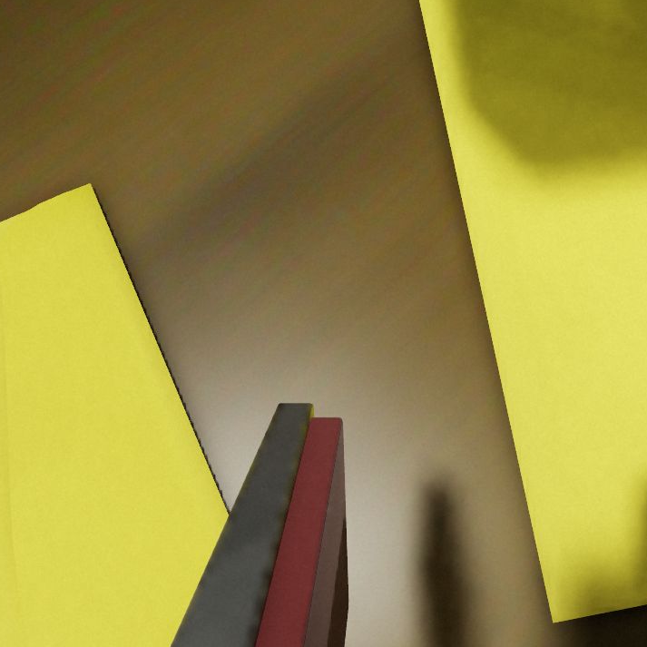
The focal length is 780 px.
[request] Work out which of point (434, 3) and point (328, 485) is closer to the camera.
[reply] point (328, 485)
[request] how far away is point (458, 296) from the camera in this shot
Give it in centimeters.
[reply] 18.8
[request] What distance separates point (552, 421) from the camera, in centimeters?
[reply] 17.3
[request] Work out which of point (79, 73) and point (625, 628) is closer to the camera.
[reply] point (625, 628)
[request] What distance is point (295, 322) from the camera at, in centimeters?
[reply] 19.0
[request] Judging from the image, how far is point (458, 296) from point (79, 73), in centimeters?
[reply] 12.0
